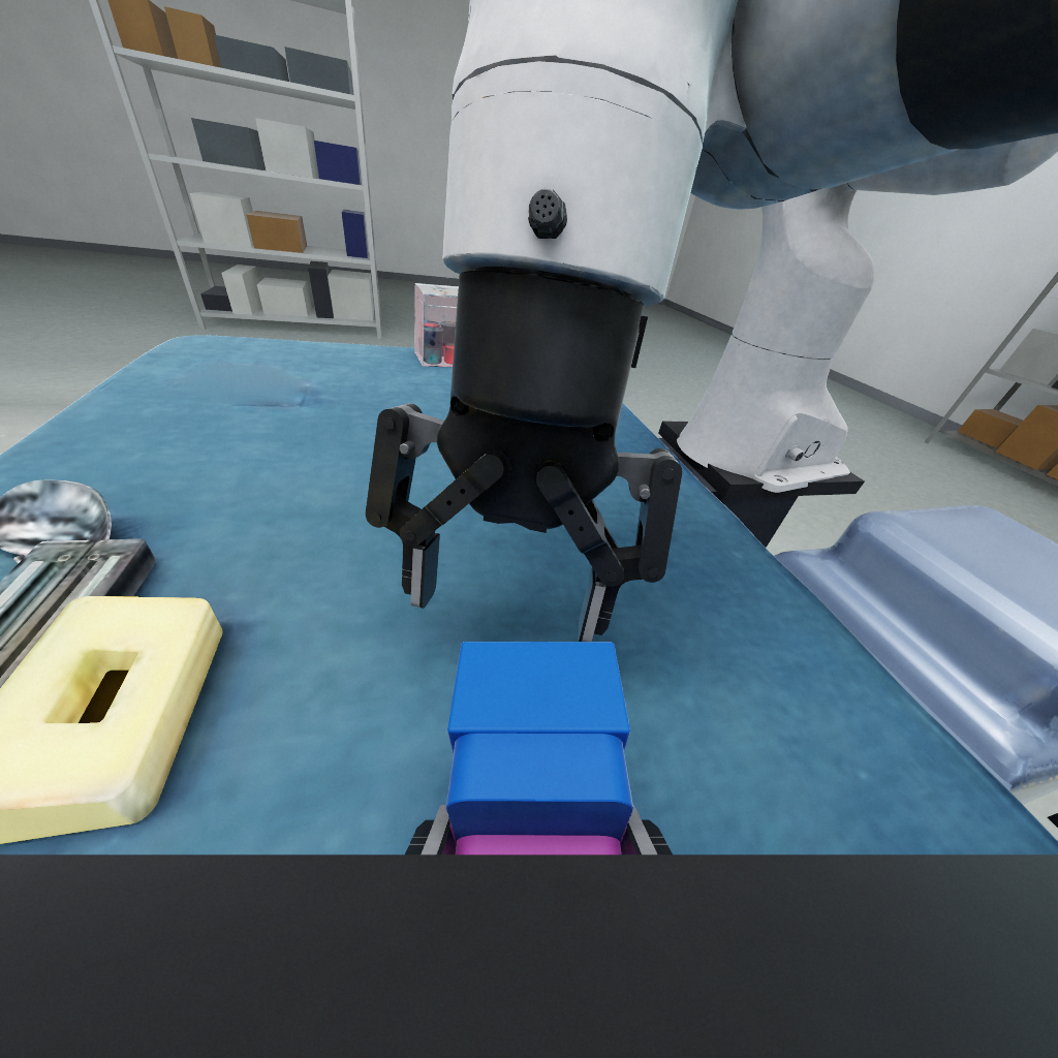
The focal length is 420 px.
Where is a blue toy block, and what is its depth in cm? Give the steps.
Position in the image: (561, 702)
Endpoints: (450, 741), (627, 741)
Apparent size = 627 - 450 = 177 px
True size ≈ 6.1 cm
Depth = focal length * true size / apparent size = 420 * 6.1 / 177 = 14.5 cm
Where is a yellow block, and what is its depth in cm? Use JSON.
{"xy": [92, 754], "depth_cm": 18.2}
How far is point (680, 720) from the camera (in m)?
0.263
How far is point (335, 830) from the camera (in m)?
0.197
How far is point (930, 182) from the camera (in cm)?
33.6
